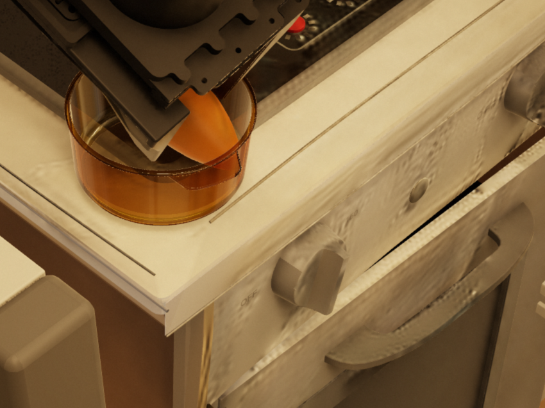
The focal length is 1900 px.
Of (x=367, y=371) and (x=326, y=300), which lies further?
(x=367, y=371)

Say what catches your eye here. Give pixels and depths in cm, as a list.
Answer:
- gray stove knob (310, 277): 90.2 cm

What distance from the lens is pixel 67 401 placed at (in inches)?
19.12

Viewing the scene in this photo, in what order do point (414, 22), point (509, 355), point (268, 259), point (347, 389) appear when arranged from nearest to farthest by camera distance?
point (268, 259) → point (414, 22) → point (347, 389) → point (509, 355)

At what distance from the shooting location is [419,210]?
3.268 feet

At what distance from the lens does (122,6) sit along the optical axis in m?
0.746

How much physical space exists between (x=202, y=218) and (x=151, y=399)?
0.469 ft

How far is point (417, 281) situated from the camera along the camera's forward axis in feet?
3.368

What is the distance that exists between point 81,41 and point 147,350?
21.3 cm

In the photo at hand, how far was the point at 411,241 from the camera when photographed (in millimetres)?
1009

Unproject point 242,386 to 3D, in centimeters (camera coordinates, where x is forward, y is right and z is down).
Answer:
(94.0, -1.5, 9.0)

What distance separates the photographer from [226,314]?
88.7cm

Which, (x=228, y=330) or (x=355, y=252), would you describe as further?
(x=355, y=252)

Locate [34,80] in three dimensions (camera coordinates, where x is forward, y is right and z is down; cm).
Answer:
(90.1, -11.3, -5.9)

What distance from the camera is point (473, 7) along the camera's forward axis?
96.0cm

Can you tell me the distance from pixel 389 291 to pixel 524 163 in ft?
0.373

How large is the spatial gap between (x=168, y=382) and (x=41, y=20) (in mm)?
238

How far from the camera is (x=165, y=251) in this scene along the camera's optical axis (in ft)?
2.744
